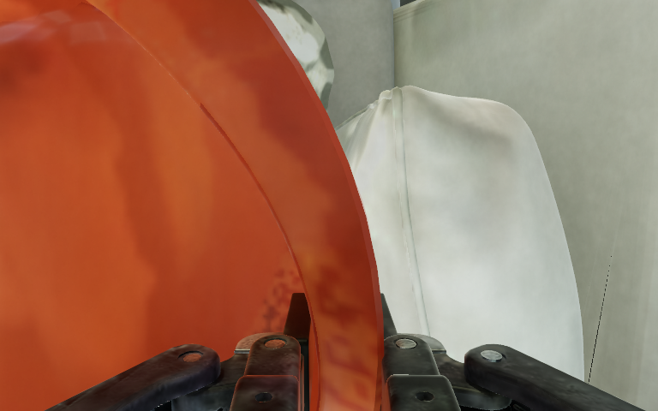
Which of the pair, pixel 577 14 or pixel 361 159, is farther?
pixel 577 14

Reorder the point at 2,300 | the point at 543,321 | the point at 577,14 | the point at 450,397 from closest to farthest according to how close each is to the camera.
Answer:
the point at 450,397 → the point at 2,300 → the point at 543,321 → the point at 577,14

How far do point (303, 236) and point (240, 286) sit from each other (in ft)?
0.401

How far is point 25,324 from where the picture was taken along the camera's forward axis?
0.207m

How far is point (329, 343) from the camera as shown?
118 mm

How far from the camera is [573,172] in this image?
43.5cm

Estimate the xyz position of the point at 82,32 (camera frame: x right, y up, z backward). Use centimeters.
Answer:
(-10.5, 7.4, -21.5)

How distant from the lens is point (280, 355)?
0.111 meters

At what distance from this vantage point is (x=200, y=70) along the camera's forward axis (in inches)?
4.54

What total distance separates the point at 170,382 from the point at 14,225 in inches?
5.84

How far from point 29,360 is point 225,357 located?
0.258 ft

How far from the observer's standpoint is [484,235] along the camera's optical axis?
10.87 inches

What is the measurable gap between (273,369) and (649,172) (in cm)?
36.6

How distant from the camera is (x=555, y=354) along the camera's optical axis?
298mm

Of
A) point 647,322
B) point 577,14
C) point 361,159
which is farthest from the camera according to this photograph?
point 577,14

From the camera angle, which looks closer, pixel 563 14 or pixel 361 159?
pixel 361 159

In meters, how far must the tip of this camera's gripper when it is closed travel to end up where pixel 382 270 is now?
0.141

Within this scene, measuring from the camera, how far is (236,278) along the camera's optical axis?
0.227 m

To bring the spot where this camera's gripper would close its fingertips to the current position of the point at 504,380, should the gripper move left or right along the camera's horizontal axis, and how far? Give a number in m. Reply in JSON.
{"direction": "right", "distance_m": 0.033}

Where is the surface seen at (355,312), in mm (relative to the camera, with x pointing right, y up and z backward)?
(6, -24, -111)

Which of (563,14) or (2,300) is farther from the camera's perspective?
(563,14)

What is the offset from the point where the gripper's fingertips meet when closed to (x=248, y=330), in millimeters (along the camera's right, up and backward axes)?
(-39, -17, -60)

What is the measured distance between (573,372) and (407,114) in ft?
0.625

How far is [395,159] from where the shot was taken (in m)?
0.275

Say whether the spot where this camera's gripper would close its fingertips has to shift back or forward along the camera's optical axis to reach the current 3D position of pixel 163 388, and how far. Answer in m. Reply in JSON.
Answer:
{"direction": "back", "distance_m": 0.062}

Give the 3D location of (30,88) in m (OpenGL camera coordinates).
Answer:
(-0.126, 0.049, -0.212)

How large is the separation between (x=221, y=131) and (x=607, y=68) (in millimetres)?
383
